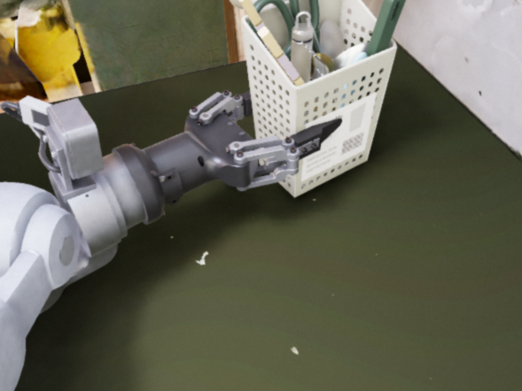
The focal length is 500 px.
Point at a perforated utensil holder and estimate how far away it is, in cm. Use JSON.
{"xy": [313, 168], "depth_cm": 47.8}
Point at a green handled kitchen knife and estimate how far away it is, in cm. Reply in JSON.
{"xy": [387, 6], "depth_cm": 40.4}
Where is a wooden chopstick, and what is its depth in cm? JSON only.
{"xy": [250, 8], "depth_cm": 36.7}
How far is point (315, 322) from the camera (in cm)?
39.7
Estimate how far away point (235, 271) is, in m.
0.441
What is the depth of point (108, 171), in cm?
38.2
